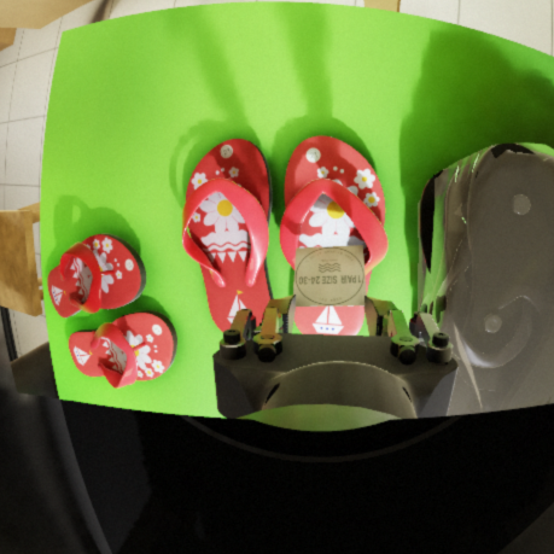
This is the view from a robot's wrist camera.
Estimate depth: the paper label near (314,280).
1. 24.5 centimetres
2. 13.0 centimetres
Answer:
1.
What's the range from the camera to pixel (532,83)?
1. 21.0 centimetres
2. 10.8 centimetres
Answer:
1.
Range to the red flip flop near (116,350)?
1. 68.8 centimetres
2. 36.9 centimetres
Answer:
2.
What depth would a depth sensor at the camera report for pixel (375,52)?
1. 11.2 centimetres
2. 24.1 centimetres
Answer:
2.
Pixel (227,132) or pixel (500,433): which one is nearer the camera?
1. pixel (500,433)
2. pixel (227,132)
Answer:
1.
